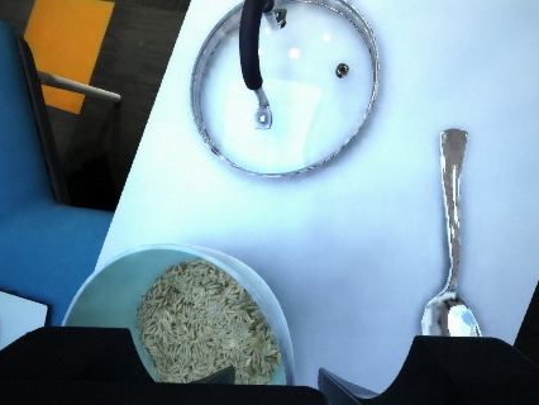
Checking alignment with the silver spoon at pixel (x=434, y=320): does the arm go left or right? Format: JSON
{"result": "right"}
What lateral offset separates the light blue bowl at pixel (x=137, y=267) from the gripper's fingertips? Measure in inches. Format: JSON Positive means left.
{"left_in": 3.9}
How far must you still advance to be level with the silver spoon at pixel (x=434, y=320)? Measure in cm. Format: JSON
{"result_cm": 2.6}
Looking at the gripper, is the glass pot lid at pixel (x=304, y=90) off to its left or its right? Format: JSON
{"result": "right"}
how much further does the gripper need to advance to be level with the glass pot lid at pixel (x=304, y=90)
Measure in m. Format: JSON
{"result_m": 0.067}
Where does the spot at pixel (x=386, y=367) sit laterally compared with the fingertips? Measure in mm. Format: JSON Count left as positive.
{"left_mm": -82}
